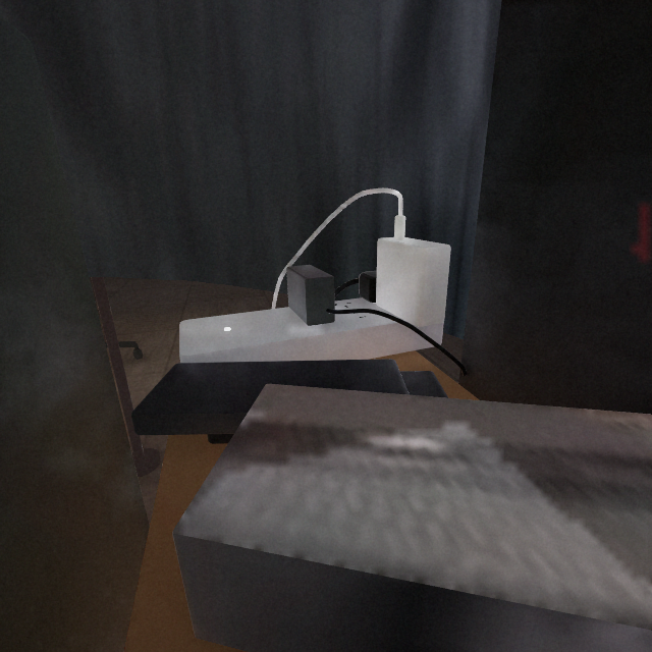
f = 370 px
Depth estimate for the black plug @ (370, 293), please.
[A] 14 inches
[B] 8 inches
A
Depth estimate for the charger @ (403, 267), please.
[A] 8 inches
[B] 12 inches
B
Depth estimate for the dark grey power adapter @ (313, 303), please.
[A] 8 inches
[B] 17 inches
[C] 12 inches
C
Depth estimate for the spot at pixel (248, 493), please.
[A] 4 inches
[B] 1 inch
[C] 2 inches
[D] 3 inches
A
